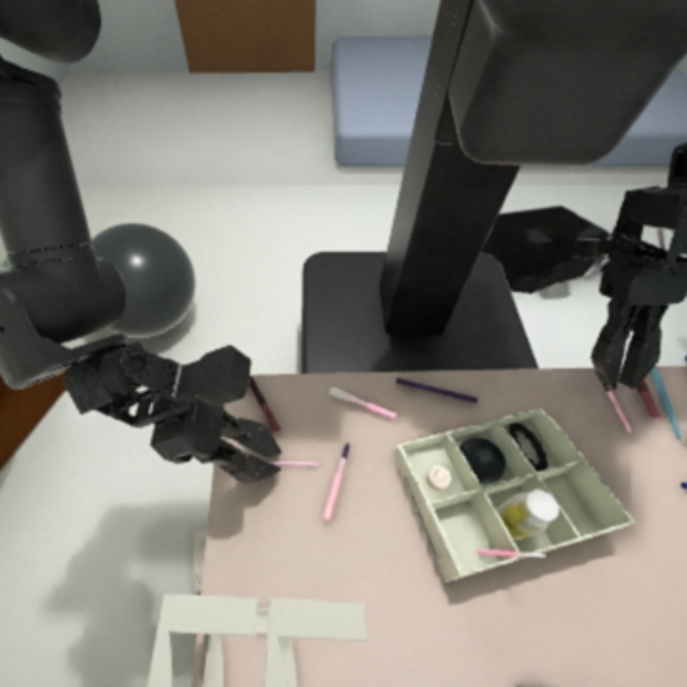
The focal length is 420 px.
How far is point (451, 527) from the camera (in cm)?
54.2
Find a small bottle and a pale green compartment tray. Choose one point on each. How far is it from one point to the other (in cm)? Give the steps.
Small bottle: pixel (542, 510), depth ≈ 46.7 cm
Pale green compartment tray: pixel (468, 523), depth ≈ 54.4 cm
Offset across the image ≈ 7.1 cm
Depth offset = 54.4 - 46.7 = 7.7 cm
Straight-line distance = √(offset across the image² + depth offset²) = √(7.1² + 7.7²) = 10.5 cm
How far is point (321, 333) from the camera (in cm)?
107.1
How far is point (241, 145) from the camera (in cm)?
216.3
